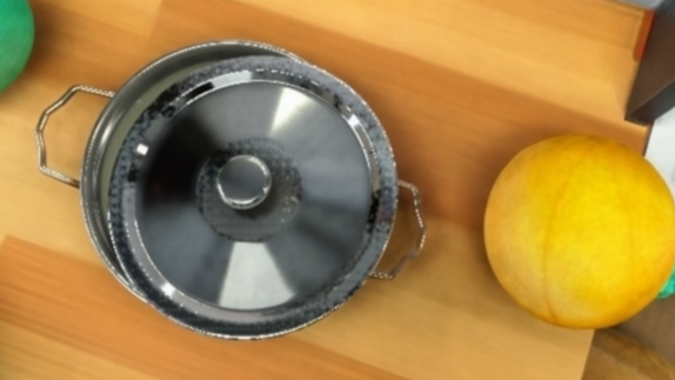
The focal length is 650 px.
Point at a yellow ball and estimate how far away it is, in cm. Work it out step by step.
Position in the image: (554, 239)
Endpoints: (511, 160), (651, 300)
Size in pixels = √((651 − 511)² + (300 − 160)²) = 198 px
Actual size ≈ 6.1 cm
Distance from the camera = focal length × actual size / size in pixels = 650 × 6.1 / 198 = 20.0 cm
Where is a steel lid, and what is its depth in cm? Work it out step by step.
Position in the image: (300, 191)
Endpoints: (120, 264), (385, 131)
Size in pixels = √((385 − 120)² + (264 − 131)²) = 297 px
Actual size ≈ 9.9 cm
Distance from the camera = focal length × actual size / size in pixels = 650 × 9.9 / 297 = 21.7 cm
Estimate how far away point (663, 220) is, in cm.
19.5
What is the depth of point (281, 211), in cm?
21.5
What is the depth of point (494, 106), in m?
0.259
